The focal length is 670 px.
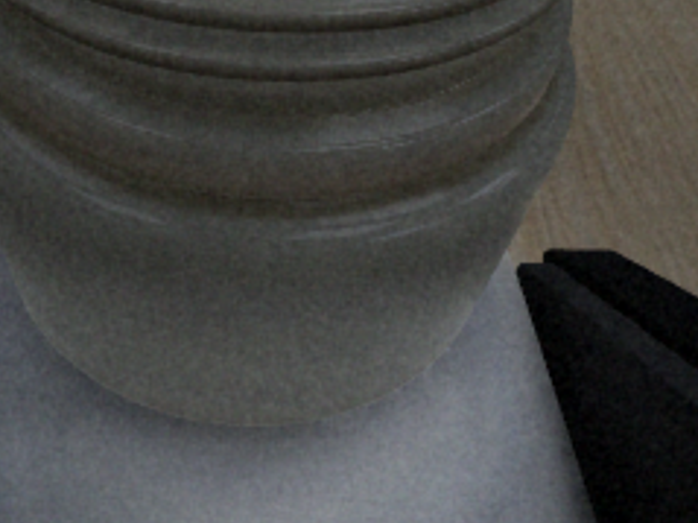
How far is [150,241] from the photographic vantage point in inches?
1.07

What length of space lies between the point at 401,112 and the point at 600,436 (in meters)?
0.034

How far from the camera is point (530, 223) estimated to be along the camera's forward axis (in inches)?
12.28

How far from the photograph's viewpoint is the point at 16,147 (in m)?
0.028

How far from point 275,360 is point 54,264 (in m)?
0.012

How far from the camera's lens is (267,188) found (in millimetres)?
27

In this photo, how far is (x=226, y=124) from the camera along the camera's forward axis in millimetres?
26

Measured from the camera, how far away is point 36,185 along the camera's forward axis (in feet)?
0.091

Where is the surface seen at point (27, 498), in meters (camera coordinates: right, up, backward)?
(-0.019, -0.014, -0.036)

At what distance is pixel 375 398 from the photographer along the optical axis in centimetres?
4.2

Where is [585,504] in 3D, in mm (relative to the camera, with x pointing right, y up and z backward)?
(16, -17, -47)

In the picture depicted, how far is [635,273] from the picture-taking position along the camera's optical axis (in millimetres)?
61

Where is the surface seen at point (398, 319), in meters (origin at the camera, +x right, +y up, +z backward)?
(0.002, -0.003, -0.034)

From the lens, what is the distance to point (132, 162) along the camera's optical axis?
2.6 cm

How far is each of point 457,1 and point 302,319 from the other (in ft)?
0.049

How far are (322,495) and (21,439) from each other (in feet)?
0.061
